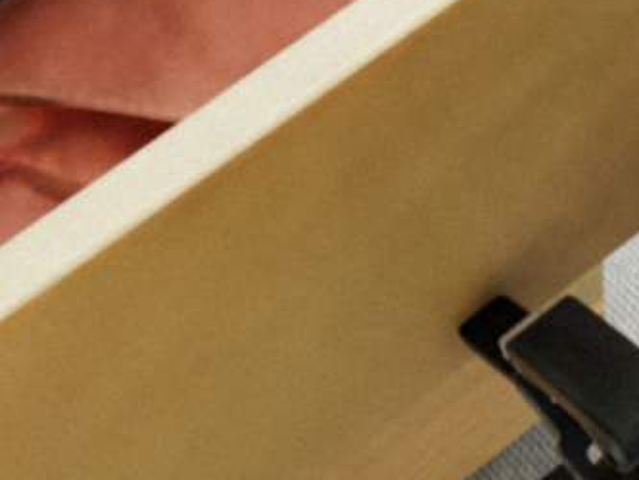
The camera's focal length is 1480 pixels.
Could you estimate how far the point at (x=409, y=227) is from the camera (cm)? Answer in JSON.
=> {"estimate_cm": 44.0}
How far is it from the point at (x=252, y=248) over to the point at (x=0, y=306) (cm)? Answer in JSON.
=> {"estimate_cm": 7.4}
Tell me: the point at (x=252, y=248) or the point at (x=392, y=452), which is nearer the camera? Answer in JSON.
=> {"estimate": "point at (x=252, y=248)"}
